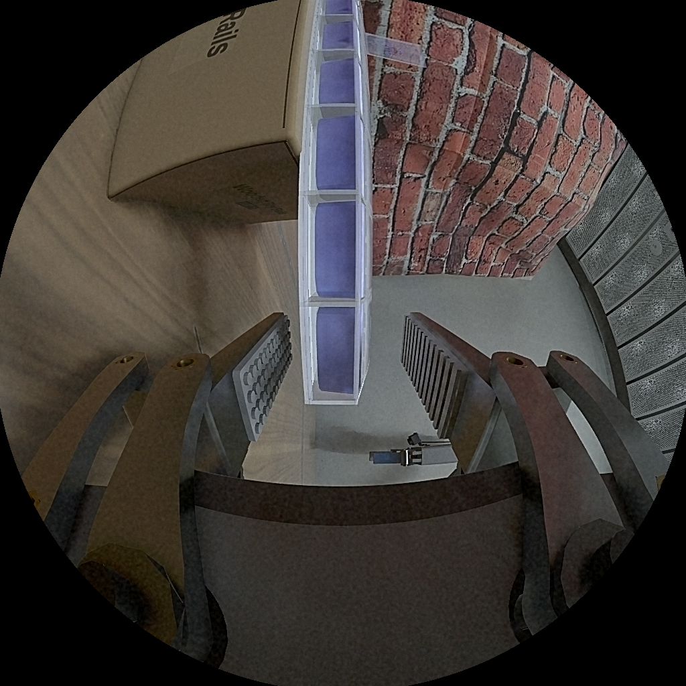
> Is the camera closer to the spot at 504,311 than to the spot at 520,502? True or false?
False.
> Measure the spot at 520,502 to the spot at 293,481, straight line. Answer in m.
Approximately 0.396 metres.
> the depth at the spot at 324,413 in m?
Approximately 0.693 metres.
> Need the farther of the spot at 583,322 and the spot at 508,369 from the camera.
The spot at 583,322.
> Tell me how far into the scene the spot at 262,308 sits, measured from the camera. Answer in m.
Approximately 0.233 metres.
> How far apart, point to point, are the spot at 262,308 and the spot at 324,413 in m?
Approximately 0.522 metres.
